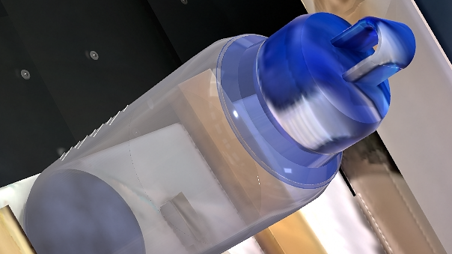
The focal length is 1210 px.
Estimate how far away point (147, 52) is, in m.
1.069
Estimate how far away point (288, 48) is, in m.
0.603
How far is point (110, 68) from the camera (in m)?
1.028
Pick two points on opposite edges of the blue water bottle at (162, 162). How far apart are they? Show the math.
Physical size ≈ 9.8 cm
Edges: (126, 107), (221, 253)
Apparent size = √((221 − 126)² + (253 − 107)²) = 174 px
